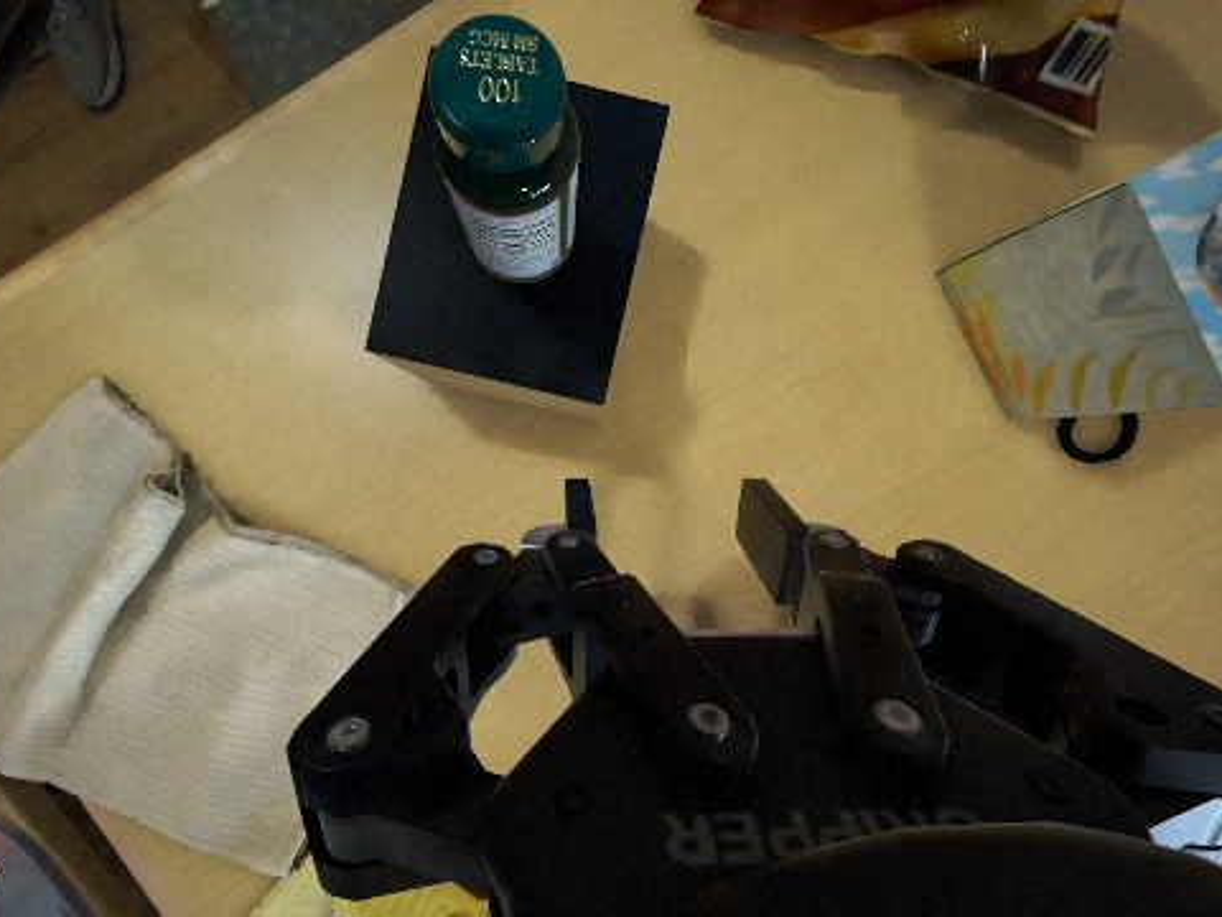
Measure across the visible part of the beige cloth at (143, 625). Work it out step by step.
Real span ≈ 21.7 cm
Edge pixels: (36, 781), (225, 509)
Apparent span = √((225 - 36)² + (781 - 509)²) = 331 px
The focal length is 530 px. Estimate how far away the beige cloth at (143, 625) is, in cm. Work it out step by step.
Distance = focal length × real span / apparent span = 530 × 21.7 / 331 = 34.7 cm
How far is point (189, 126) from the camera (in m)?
1.113
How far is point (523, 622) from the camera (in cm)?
11.9
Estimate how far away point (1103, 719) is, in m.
0.077
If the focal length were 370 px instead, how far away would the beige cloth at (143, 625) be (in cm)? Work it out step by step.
Distance = focal length × real span / apparent span = 370 × 21.7 / 331 = 24.3 cm
